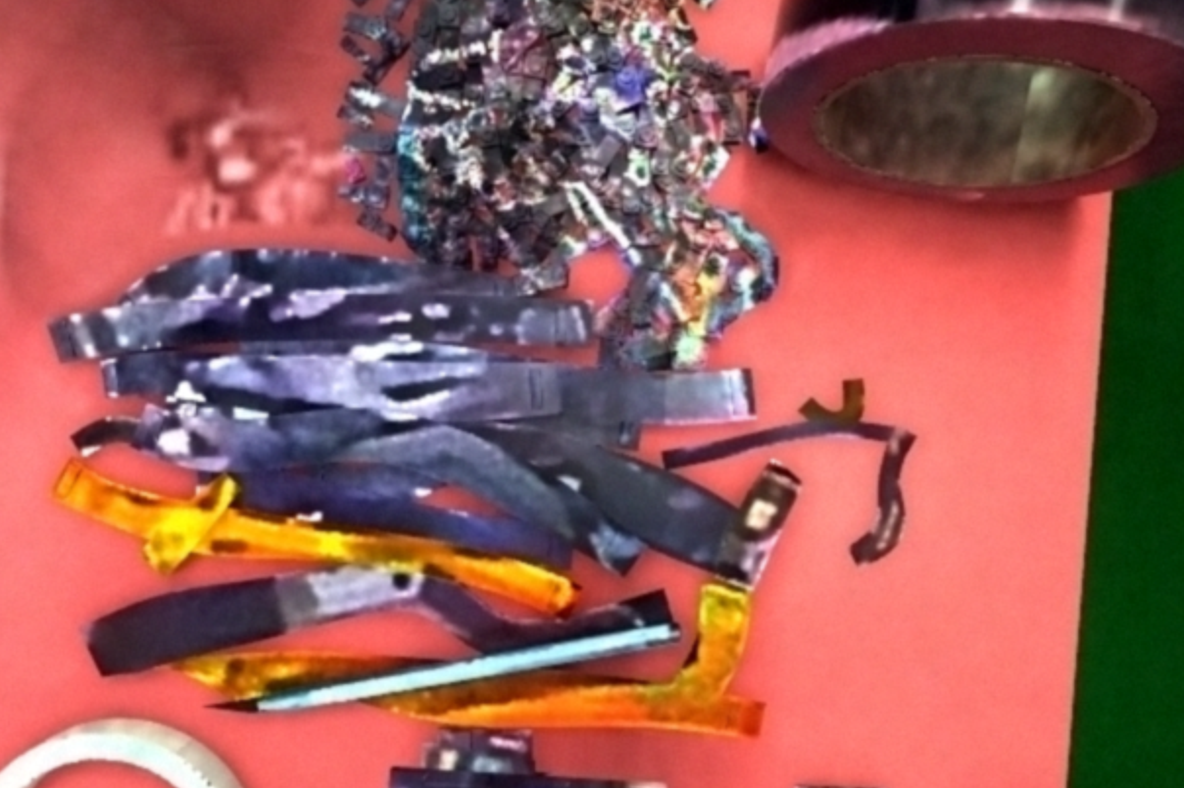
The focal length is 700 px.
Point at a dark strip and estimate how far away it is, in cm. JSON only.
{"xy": [202, 330], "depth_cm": 24.5}
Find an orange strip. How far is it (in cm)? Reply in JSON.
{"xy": [547, 700], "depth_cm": 24.9}
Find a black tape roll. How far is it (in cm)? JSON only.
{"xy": [1085, 65], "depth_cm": 14.8}
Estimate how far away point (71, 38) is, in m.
0.249
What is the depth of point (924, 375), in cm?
24.8
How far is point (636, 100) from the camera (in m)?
0.240
